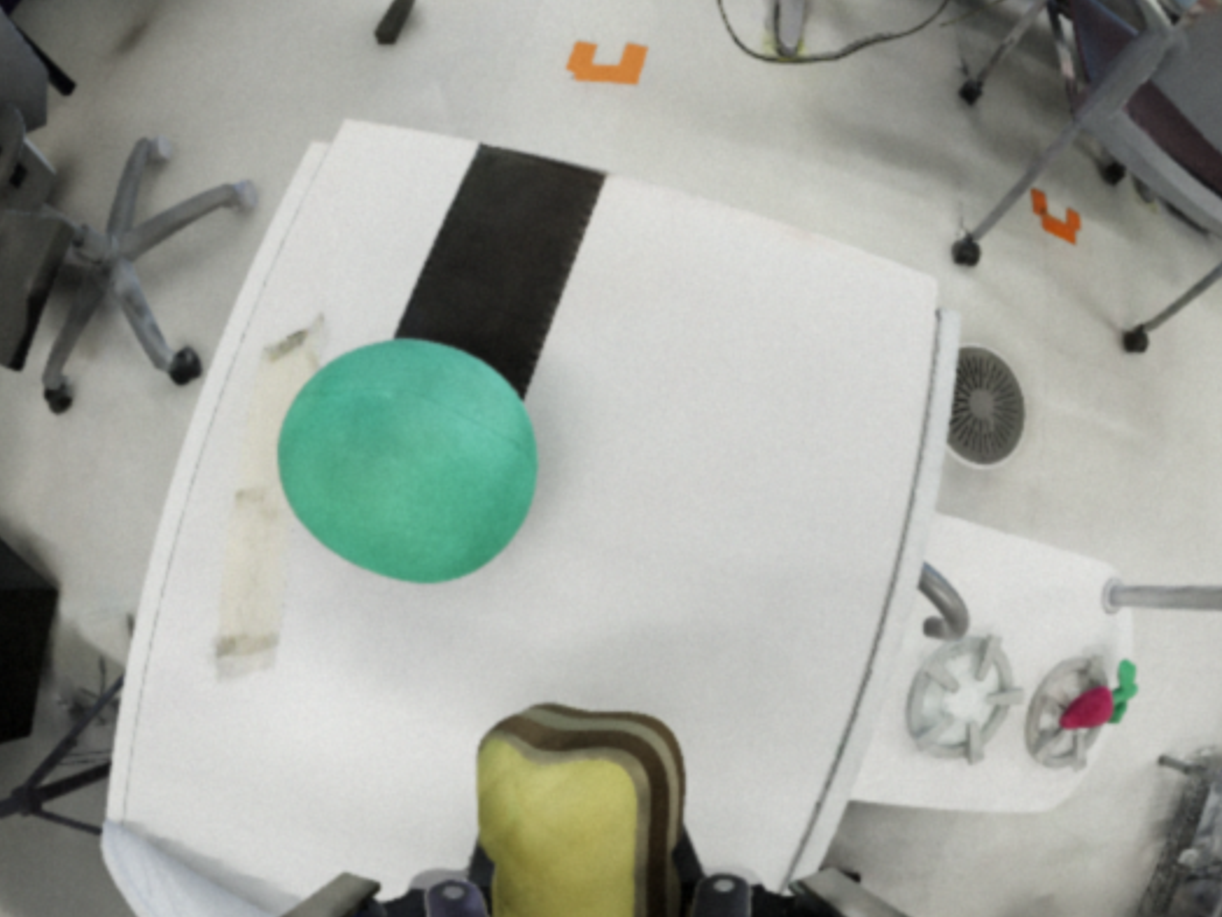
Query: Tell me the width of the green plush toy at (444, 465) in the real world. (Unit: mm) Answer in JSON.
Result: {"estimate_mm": 65}
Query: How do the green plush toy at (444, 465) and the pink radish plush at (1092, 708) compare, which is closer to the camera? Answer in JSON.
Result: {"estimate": "green plush toy"}
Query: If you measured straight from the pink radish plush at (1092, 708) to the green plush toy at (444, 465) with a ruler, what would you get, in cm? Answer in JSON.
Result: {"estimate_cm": 71.3}
